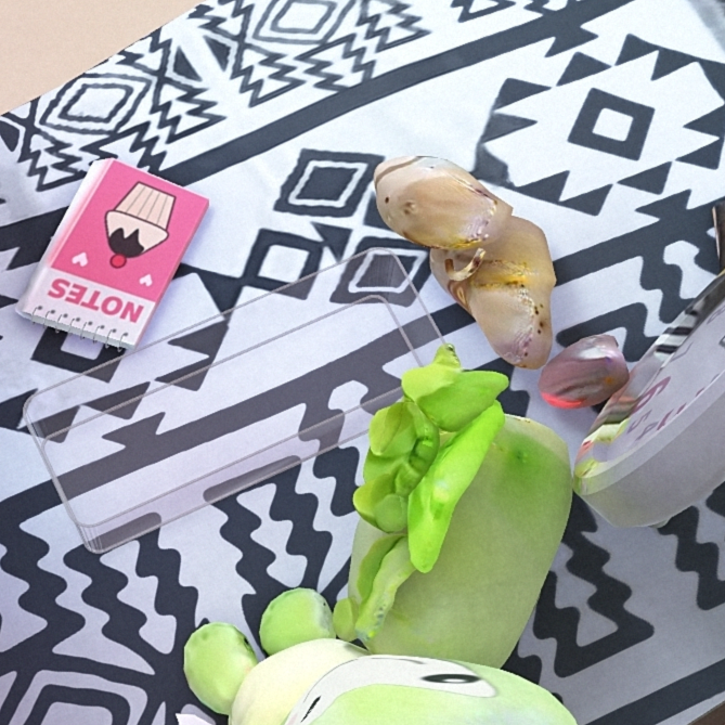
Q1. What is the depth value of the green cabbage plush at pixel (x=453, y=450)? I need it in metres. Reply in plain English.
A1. Estimated at 1.03m.

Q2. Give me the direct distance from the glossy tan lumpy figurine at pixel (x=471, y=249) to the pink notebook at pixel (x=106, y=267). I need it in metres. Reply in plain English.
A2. Roughly 0.24m in a straight line.

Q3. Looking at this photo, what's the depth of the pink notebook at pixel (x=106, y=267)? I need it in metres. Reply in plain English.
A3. Depth: 1.26m.

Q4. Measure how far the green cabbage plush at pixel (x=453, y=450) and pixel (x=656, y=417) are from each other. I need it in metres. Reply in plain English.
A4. ~0.15m

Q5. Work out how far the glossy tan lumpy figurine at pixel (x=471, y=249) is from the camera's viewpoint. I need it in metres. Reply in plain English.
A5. It's 1.24m away.

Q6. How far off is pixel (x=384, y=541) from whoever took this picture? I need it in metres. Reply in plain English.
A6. Approximately 1.07m.

